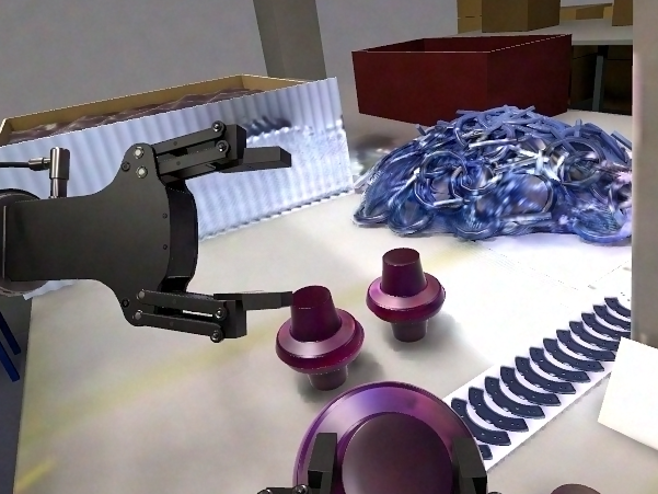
1. you're the gripper. is the white backing strip located at (x=619, y=288) less than 200 millimetres from your fingertips?
no
